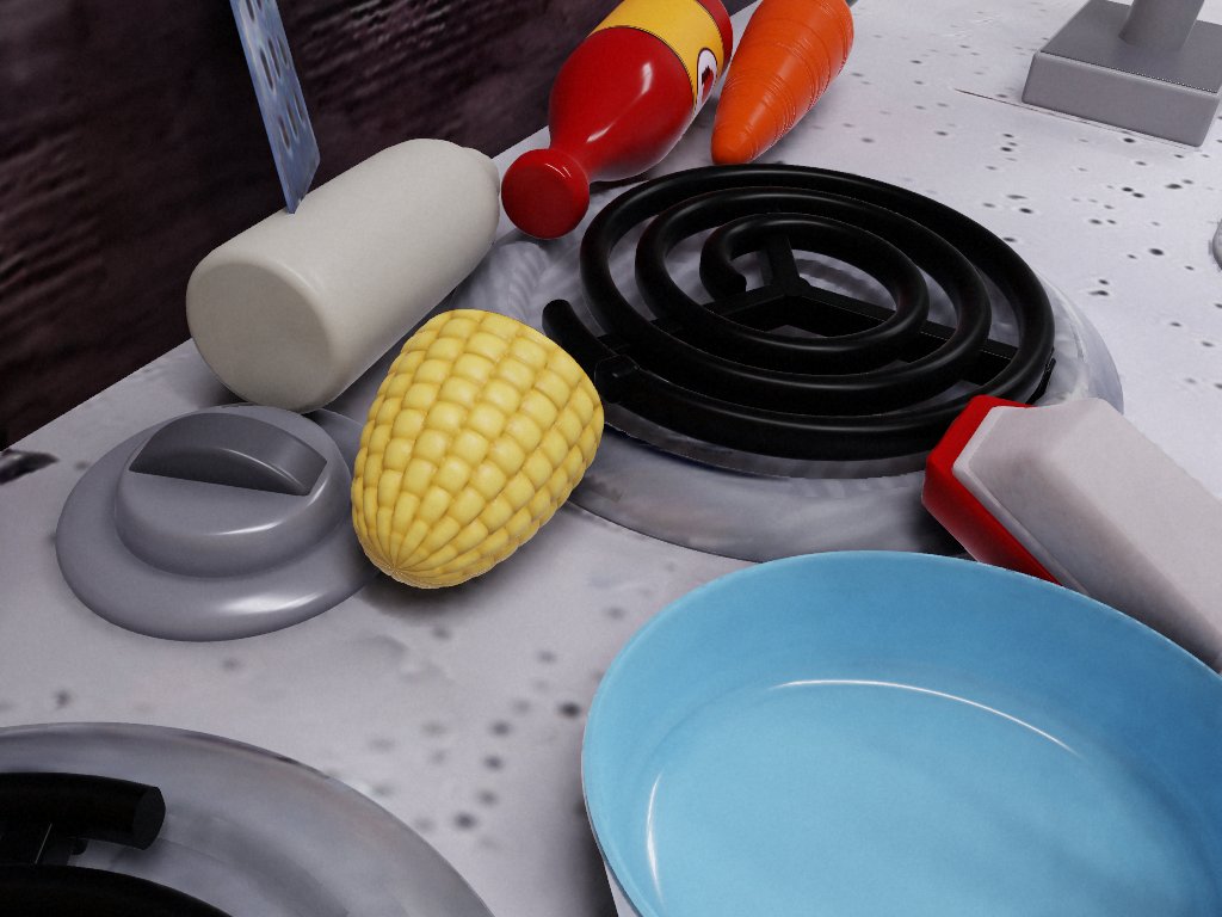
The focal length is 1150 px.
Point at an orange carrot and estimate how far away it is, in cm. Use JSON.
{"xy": [777, 67], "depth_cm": 29.3}
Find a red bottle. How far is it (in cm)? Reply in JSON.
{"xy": [652, 61], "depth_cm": 27.0}
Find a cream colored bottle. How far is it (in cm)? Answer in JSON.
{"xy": [283, 291], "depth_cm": 18.5}
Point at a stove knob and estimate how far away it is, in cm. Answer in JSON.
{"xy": [239, 502], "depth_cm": 17.7}
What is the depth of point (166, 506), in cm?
17.5
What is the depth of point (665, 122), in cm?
27.1
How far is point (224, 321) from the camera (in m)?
0.193
